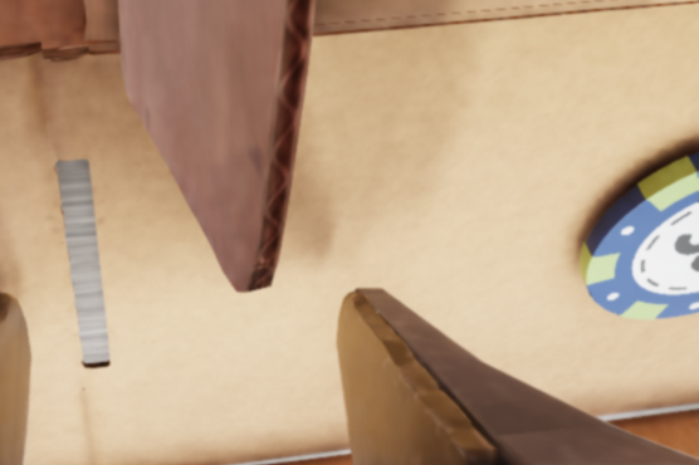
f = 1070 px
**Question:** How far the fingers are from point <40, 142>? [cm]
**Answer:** About 3 cm.

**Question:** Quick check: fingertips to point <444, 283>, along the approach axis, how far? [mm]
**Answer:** About 12 mm.

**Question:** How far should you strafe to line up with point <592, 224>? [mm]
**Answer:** Right by 64 mm.

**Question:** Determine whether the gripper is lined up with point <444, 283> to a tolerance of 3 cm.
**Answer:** No.

